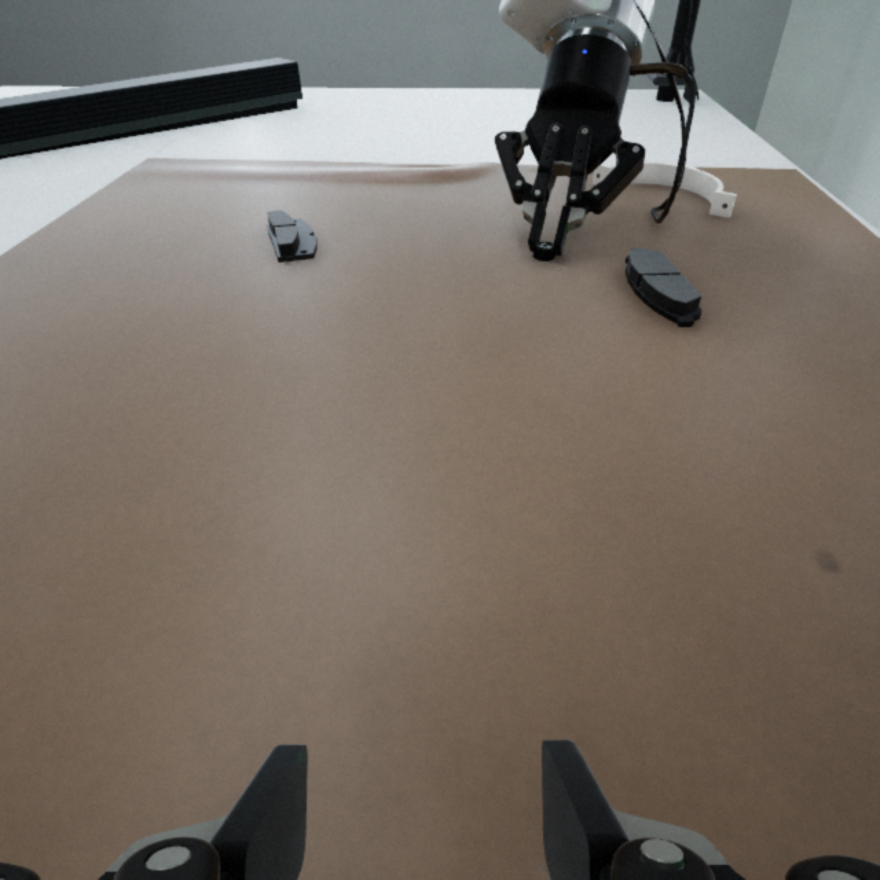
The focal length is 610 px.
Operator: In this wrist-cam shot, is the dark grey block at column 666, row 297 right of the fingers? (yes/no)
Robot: Yes.
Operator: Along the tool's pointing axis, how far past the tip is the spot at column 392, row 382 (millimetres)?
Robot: That'd be 261 millimetres.
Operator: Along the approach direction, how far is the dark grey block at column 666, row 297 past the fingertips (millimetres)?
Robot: 313 millimetres in the pointing direction.
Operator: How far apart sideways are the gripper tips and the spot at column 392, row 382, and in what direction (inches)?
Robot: Just about 1 inch to the left.
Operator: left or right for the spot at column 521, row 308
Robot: I'd say right.
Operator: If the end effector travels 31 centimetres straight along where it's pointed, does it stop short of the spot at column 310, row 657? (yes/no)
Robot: No.
